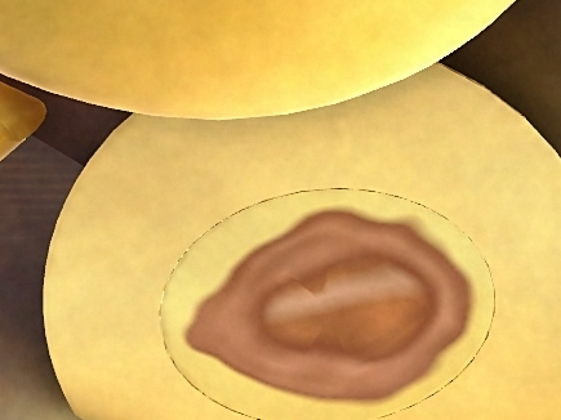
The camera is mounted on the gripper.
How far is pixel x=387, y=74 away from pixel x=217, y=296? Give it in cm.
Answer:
Pixel x=387, y=74 and pixel x=217, y=296 sit about 5.2 centimetres from each other.
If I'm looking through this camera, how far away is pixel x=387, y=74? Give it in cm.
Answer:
Pixel x=387, y=74 sits 12.5 centimetres from the camera.
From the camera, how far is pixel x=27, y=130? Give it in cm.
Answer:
From where the picture was taken, pixel x=27, y=130 is about 17.0 centimetres away.
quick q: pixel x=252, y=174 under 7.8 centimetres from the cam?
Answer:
No.
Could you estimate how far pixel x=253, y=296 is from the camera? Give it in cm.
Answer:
The camera is separated from pixel x=253, y=296 by 16.9 centimetres.
